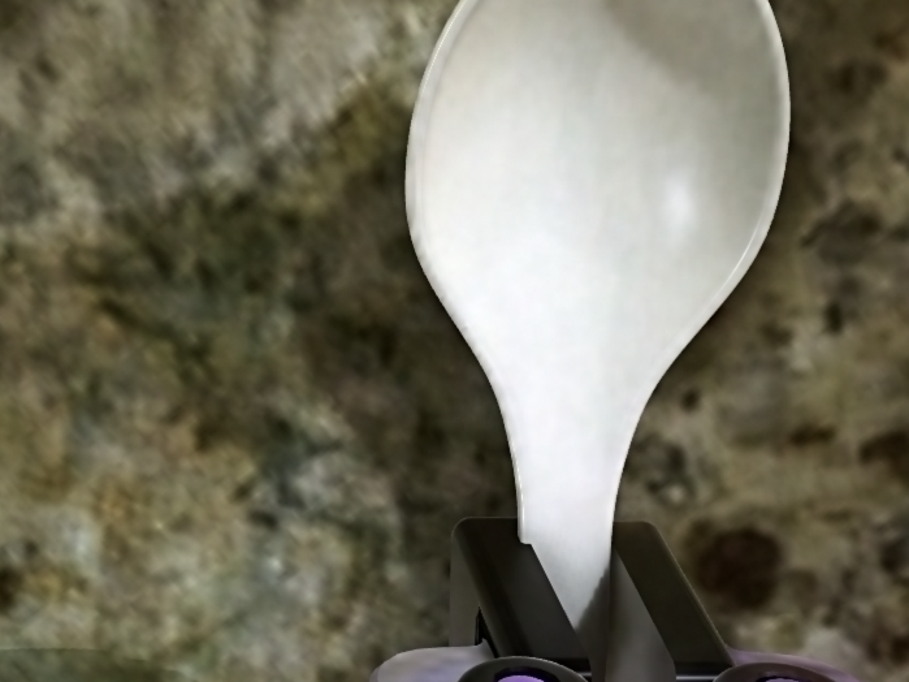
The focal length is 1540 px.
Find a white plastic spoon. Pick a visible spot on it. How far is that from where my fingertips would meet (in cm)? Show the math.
Where the fingertips would meet: pixel (544, 607), depth ≈ 17.2 cm
White plastic spoon: pixel (544, 126), depth ≈ 15.6 cm
Ahead = object depth - fingertip depth = 15.6 - 17.2 = -1.6 cm
Right of the fingertips ≈ -0.3 cm
Down from the fingertips ≈ -5.1 cm
Distance = √(ahead² + right² + down²) = √((-1.6)² + (-0.3)² + (-5.1)²) = 5.4 cm
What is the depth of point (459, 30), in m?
0.142
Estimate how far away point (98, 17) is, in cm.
16.7
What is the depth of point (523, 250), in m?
0.159
